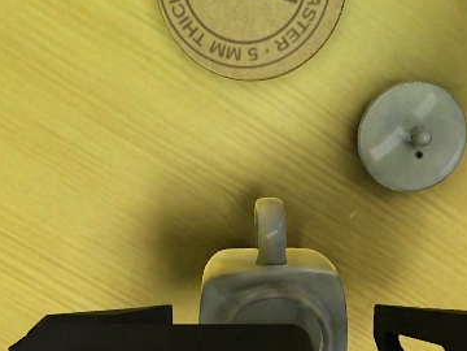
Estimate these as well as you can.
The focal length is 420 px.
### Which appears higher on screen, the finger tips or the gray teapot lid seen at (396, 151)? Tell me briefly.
The gray teapot lid seen at (396, 151) is higher in the image.

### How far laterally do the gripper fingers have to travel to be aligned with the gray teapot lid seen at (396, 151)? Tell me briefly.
About 2.5in to the right, I think.

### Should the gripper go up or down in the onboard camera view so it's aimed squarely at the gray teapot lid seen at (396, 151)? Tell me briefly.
Needs to go up.

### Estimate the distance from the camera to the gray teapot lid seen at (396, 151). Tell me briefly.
Looks like 8.2in.

